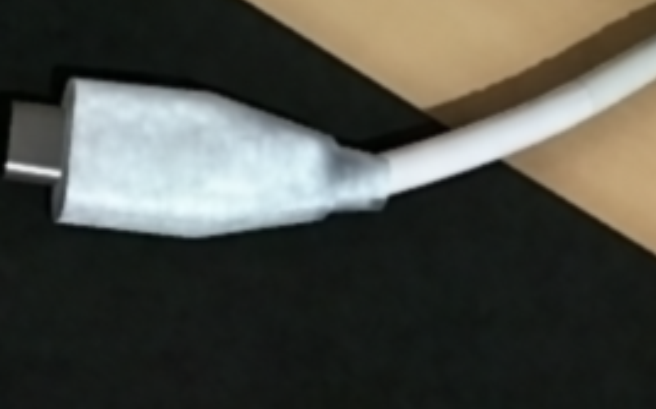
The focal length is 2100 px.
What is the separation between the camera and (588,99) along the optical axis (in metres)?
0.322

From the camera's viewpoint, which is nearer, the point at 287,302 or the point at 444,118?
the point at 287,302

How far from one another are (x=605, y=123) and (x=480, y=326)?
0.044m

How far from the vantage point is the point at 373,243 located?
310 millimetres

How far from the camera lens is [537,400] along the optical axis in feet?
1.032

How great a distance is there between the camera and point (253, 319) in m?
0.300

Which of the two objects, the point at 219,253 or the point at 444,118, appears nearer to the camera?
the point at 219,253

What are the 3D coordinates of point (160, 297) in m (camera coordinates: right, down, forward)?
(-0.023, 0.013, 0.295)

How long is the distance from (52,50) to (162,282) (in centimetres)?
3.6

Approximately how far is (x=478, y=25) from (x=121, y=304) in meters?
0.078

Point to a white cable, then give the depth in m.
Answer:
(140, 150), 0.290 m

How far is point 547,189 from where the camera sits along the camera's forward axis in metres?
0.324

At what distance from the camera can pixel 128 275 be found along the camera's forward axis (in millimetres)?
294

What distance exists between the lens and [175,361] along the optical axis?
0.964 feet

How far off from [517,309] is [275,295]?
0.129ft

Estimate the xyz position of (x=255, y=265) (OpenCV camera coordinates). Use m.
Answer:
(-0.010, 0.009, 0.302)

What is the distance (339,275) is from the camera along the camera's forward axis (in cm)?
30.7
